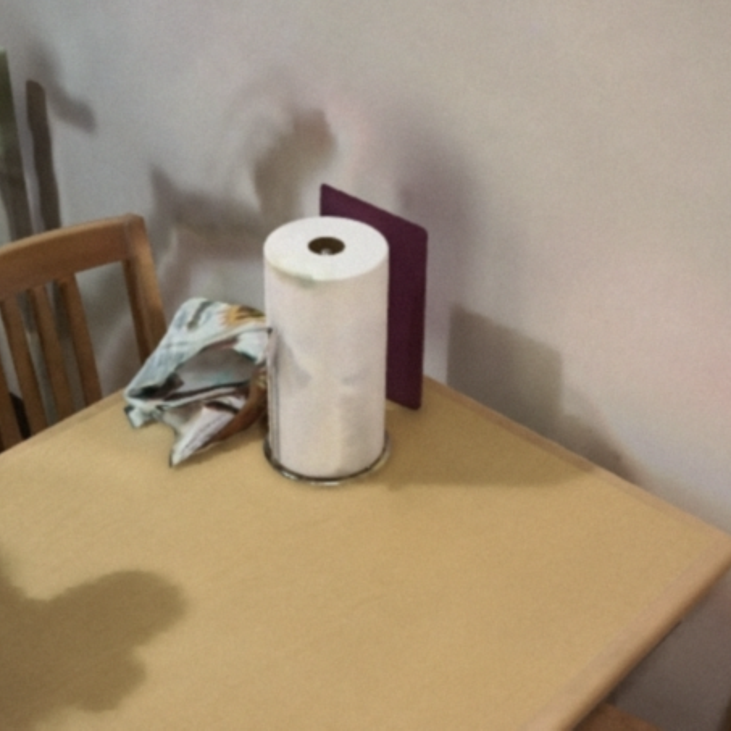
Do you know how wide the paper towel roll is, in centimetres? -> Approximately 14 cm.
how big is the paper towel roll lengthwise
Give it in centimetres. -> Approximately 31 cm.
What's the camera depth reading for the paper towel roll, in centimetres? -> Approximately 159 cm.
